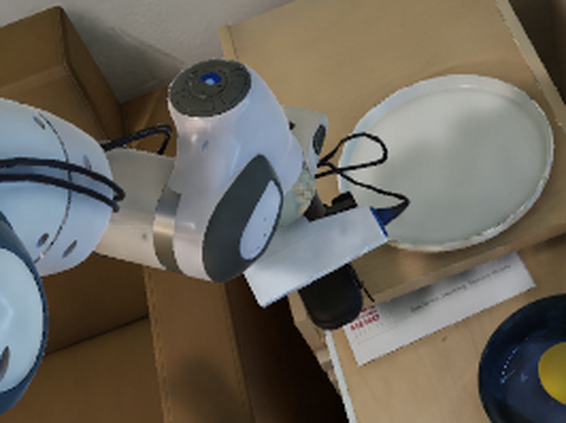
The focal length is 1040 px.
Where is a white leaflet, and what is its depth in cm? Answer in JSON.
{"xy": [492, 285], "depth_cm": 119.6}
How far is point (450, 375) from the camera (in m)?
1.147
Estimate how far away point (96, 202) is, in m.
0.646
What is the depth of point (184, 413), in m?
1.199
